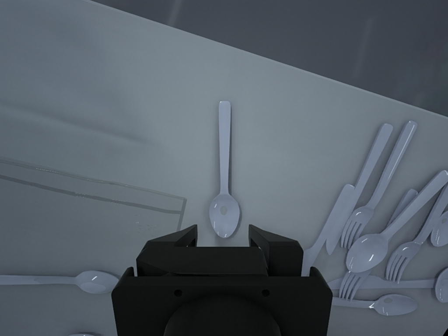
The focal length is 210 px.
Depth-wise, along the approach, the white spoon at <218, 225> lies in front of the fingers by 4.0 centimeters.
The forward distance from the fingertips along the approach axis to pixel <420, 247> is 3.6 centimeters.
To line the gripper up with the white knife at <318, 244> in its own frame, it must move 4.3 centimeters down.
For alignment with pixel <366, 178>, the direction of travel is right.
Lining up the fingers on pixel <420, 247> means moving them 23.0 centimeters to the right and 4.4 centimeters down.
The up/down move of the end effector in its own frame that lines it up with pixel <366, 178> is 4.0 centimeters up.
